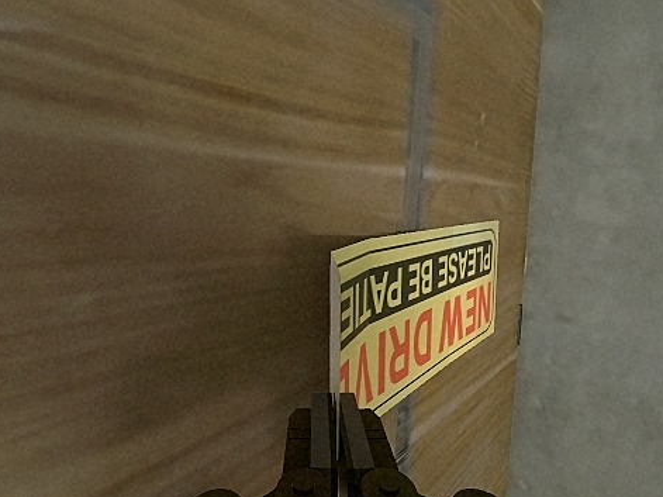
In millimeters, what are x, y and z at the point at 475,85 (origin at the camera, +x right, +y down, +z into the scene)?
(103, -119, 264)

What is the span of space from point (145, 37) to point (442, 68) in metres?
0.18

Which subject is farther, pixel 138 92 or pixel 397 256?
pixel 397 256

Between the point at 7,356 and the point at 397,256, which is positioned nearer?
the point at 7,356

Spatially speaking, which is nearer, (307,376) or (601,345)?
(307,376)

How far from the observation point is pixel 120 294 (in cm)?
10.6

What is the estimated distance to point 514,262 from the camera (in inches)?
14.56

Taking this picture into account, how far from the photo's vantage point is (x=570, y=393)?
0.38 metres

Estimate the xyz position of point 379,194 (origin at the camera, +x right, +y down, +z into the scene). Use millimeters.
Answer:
(25, -29, 194)

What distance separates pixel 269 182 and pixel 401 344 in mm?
129

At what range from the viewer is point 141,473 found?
119 mm

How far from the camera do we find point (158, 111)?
10.6 centimetres

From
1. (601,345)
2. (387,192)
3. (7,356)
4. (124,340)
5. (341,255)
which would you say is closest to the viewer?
(7,356)

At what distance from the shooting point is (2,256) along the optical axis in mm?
84

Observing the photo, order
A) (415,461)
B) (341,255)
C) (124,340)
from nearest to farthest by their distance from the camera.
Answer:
(124,340)
(341,255)
(415,461)

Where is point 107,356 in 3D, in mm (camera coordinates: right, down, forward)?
(-66, 31, 106)

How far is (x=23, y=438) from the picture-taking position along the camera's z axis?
0.09 m

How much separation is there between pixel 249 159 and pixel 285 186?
0.02 m

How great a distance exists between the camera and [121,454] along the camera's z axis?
0.11 meters

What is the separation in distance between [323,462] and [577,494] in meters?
0.42

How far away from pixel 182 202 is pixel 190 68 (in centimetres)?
4.3

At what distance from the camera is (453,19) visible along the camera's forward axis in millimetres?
231

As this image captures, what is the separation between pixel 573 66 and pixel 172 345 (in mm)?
415
